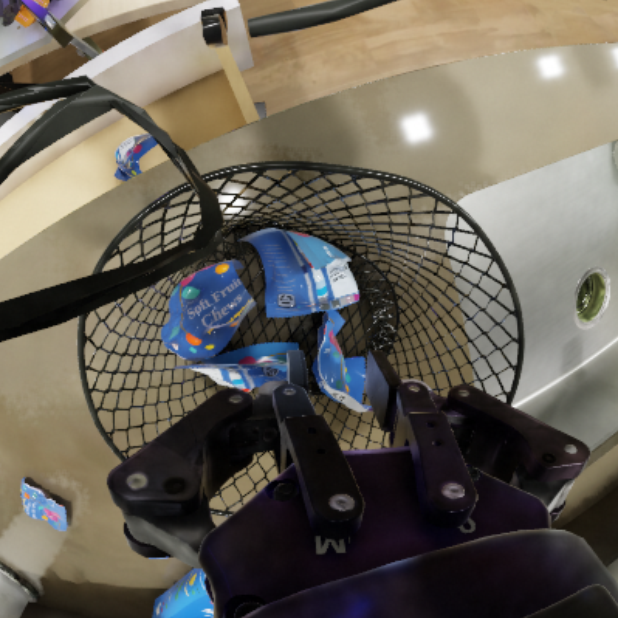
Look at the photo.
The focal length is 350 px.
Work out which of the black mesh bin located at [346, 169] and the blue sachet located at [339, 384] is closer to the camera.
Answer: The black mesh bin
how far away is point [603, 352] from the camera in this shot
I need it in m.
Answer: 0.497 m
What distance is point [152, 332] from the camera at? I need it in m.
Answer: 0.239 m
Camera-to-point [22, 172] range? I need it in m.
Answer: 0.308 m
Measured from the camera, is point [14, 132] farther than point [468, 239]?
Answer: No
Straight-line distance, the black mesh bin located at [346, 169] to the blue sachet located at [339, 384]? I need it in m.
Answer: 0.131 m
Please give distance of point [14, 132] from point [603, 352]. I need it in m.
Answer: 0.919 m
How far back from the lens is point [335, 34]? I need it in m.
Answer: 0.938 m
